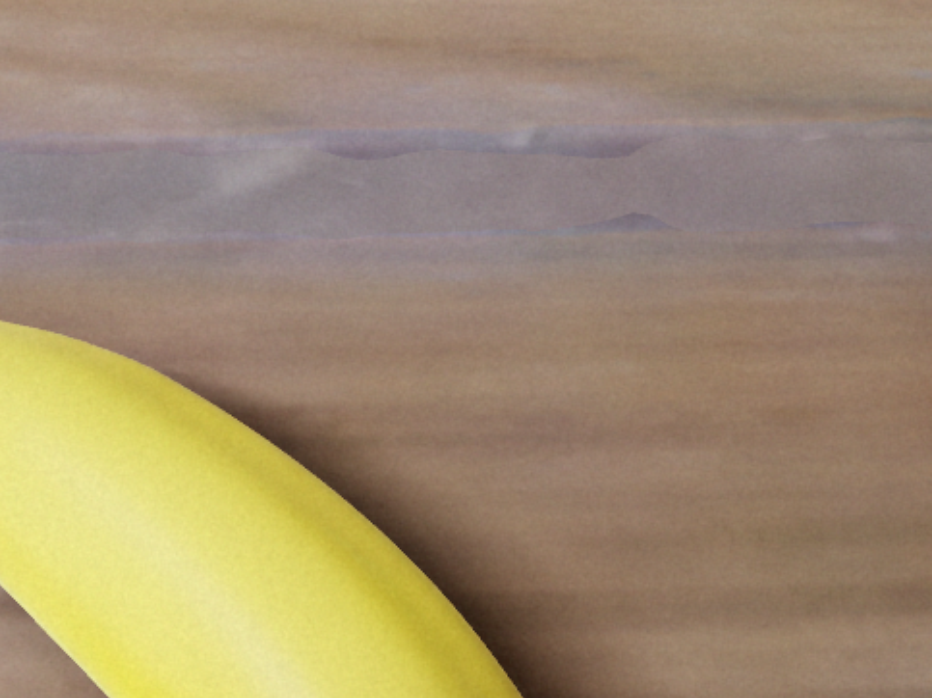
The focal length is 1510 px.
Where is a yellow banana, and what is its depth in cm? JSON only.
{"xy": [205, 579], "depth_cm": 16.1}
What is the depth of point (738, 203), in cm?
23.4
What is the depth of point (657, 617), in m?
0.198
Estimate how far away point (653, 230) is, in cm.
23.1
